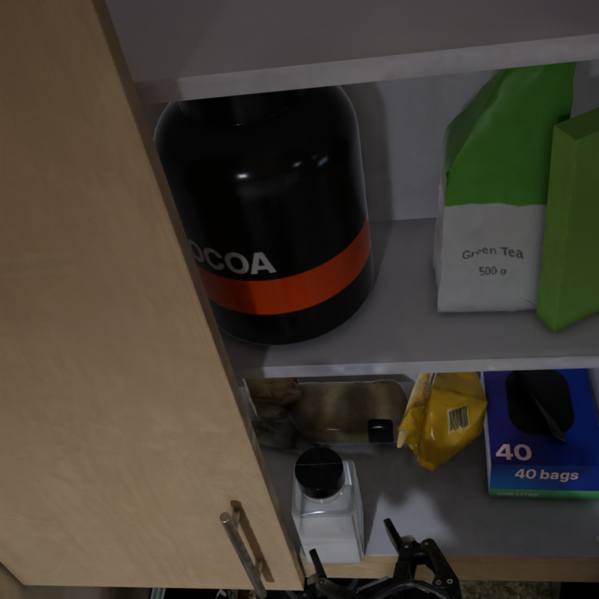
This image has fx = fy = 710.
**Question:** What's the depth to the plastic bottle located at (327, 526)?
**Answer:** 819 mm

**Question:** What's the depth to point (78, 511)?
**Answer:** 830 mm

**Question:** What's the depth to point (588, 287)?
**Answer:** 672 mm

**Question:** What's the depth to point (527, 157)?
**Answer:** 608 mm

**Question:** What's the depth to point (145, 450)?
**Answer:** 720 mm

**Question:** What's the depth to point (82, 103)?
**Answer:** 437 mm

